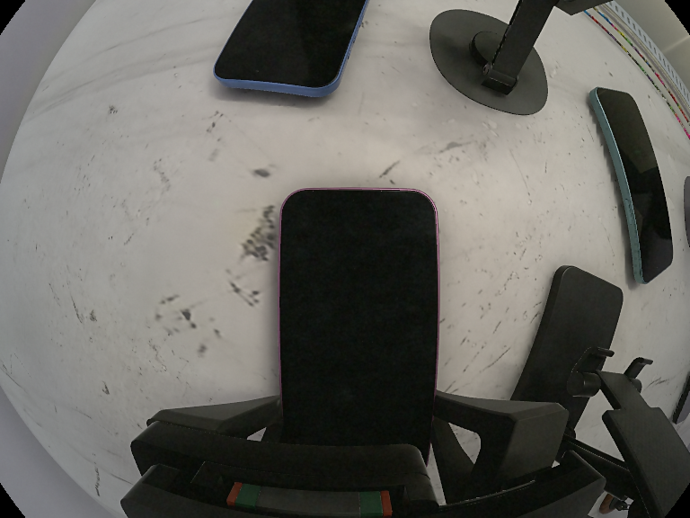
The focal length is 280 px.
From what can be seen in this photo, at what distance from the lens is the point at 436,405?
11.2 cm

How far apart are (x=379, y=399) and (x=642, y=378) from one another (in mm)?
255

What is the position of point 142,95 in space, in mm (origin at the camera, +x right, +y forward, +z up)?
(-134, 132, 108)

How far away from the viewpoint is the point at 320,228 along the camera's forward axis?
0.12 m

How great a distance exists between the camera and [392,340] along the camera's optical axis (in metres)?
0.12

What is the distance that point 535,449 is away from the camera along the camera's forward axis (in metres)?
0.06

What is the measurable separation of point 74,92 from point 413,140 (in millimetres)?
281

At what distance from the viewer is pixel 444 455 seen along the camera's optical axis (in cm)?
9.7

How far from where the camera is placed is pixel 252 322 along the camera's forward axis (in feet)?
0.45

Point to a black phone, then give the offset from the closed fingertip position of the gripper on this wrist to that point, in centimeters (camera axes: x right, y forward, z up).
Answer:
(384, 254), offset (1.1, -0.7, 7.7)

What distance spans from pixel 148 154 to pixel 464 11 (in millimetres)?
222

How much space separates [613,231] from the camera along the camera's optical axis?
0.13 m

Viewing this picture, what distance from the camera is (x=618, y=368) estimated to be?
5.28 inches

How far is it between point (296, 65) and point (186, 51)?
8.9 cm

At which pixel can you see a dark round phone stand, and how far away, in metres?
(474, 47), 0.121 metres

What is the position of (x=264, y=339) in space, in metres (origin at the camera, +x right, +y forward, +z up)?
(-0.041, 0.136, -0.041)
